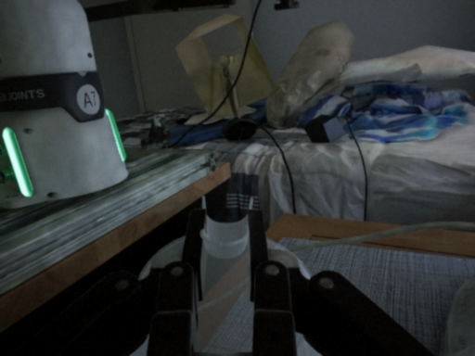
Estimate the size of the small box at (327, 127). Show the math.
Actual size ≈ 10.0 cm
Edge pixels: (309, 138), (338, 121)
Size in the image = √((338 − 309)² + (138 − 121)²) = 34 px
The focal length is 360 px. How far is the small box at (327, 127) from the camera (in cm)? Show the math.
Distance from the camera = focal length × actual size / size in the image = 360 × 10.0 / 34 = 105.9 cm
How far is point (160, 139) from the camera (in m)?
0.75
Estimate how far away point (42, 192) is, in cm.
42.1
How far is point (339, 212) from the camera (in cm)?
86.7
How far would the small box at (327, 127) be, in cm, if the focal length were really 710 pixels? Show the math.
Distance from the camera = focal length × actual size / size in the image = 710 × 10.0 / 34 = 208.8 cm
